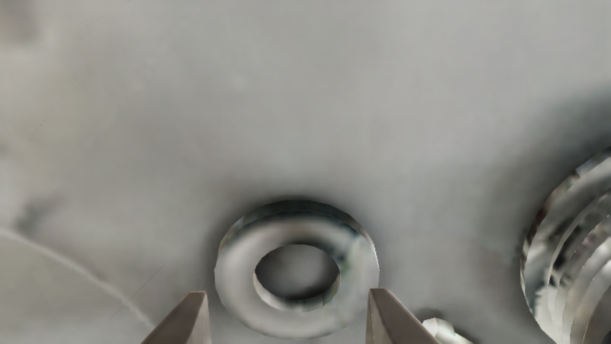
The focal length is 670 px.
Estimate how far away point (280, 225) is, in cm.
12.4
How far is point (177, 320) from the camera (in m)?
0.097
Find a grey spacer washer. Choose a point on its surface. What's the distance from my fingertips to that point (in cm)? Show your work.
Where the fingertips would meet: pixel (288, 317), depth ≈ 11.5 cm
Grey spacer washer: pixel (234, 253), depth ≈ 12.7 cm
Ahead = object depth - fingertip depth = 12.7 - 11.5 = 1.2 cm
Right of the fingertips ≈ -1.1 cm
Down from the fingertips ≈ -0.9 cm
Straight-line distance = √(ahead² + right² + down²) = √(1.2² + (-1.1)² + (-0.9)²) = 1.9 cm
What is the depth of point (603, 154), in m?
0.121
